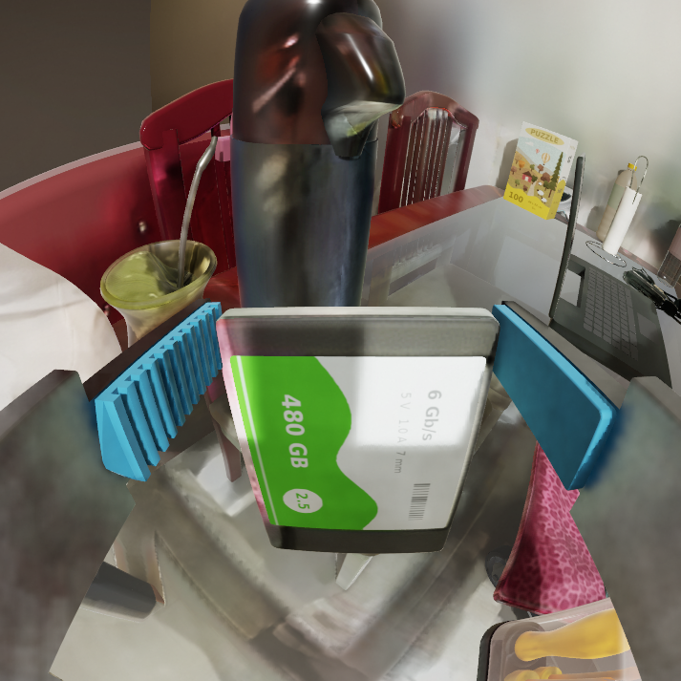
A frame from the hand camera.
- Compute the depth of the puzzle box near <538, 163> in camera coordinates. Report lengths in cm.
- approximately 81.9 centimeters
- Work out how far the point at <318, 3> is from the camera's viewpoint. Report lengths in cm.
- approximately 13.2 centimeters
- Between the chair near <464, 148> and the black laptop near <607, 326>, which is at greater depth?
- the chair
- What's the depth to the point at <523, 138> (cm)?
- approximately 81.8 centimeters
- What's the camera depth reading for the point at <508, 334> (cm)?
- approximately 7.2 centimeters
